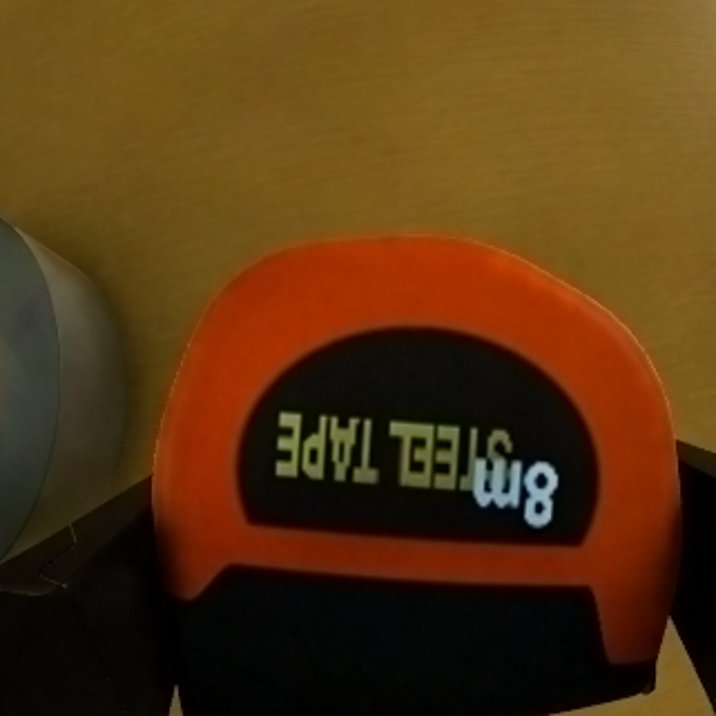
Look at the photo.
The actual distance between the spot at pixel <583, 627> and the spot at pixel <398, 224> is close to 15.3 cm.
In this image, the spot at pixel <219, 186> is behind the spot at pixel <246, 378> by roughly 12.3 cm.
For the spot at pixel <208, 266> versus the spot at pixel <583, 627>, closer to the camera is the spot at pixel <583, 627>.
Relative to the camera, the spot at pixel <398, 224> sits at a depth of 19.7 cm.
